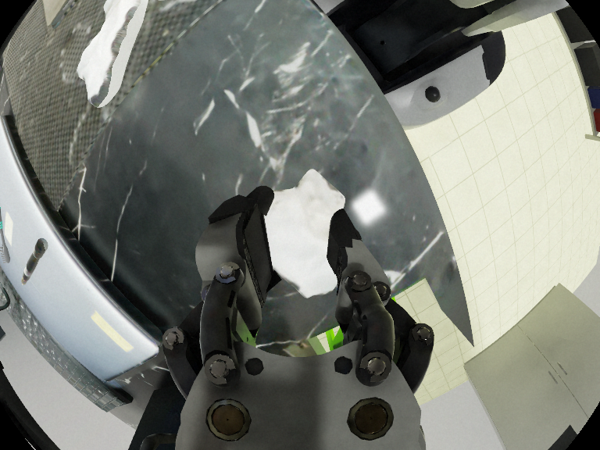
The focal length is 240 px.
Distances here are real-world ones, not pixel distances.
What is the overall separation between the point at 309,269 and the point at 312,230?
0.93 inches

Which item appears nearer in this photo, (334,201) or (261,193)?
(261,193)

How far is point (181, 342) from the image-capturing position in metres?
0.070

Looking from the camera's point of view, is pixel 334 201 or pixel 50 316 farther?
pixel 50 316

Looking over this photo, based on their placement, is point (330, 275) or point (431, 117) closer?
point (330, 275)

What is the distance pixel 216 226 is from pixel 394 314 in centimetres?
7.7

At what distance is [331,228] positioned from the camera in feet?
0.372

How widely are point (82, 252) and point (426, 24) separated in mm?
895

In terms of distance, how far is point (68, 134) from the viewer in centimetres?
13.9

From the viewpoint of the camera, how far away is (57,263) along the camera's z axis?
0.526ft

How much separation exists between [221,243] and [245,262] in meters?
0.012

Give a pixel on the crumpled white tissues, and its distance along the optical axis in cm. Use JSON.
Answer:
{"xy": [97, 71], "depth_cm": 10.5}

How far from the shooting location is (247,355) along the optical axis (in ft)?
0.207

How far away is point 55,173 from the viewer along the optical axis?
5.95 inches

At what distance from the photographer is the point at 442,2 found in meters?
0.354

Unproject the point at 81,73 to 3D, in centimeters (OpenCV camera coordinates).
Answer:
(-16.8, -11.6, 10.2)

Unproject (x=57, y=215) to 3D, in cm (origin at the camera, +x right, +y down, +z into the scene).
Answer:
(-26.3, -1.1, 16.5)

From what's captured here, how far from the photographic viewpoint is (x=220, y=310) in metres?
0.067
